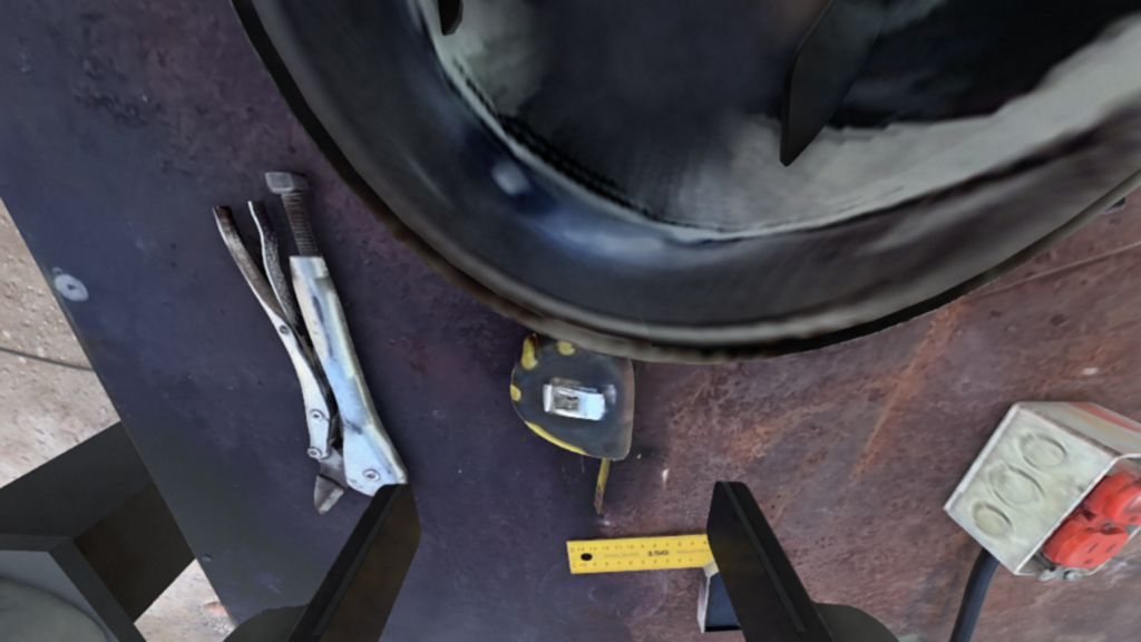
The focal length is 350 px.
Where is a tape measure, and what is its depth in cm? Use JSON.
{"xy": [558, 376], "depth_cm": 18.1}
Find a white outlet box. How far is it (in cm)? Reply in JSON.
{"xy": [1035, 512], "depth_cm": 21.6}
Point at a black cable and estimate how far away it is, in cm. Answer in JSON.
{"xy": [986, 570], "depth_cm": 26.7}
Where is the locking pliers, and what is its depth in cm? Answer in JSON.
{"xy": [319, 333], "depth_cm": 18.8}
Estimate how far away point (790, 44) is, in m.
0.141
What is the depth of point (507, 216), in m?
0.119
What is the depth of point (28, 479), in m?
0.362
